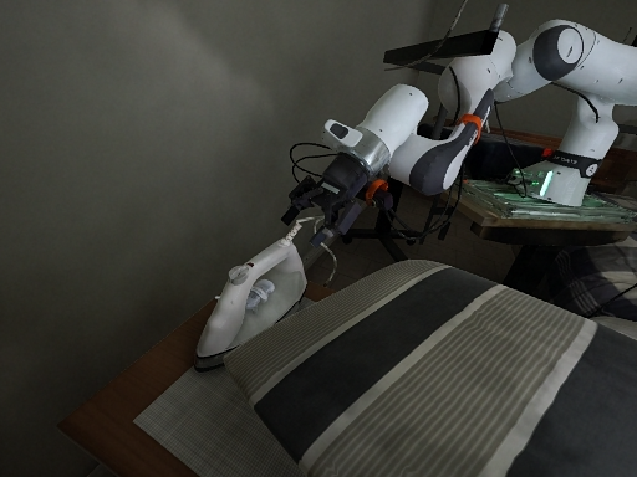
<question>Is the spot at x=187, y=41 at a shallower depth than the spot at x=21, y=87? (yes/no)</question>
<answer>No.</answer>
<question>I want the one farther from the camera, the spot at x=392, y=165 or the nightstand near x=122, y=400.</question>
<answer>The spot at x=392, y=165.</answer>
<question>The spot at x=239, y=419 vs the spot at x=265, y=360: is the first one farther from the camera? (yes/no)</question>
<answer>Yes.</answer>
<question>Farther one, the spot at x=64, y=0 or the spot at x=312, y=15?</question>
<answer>The spot at x=312, y=15.</answer>
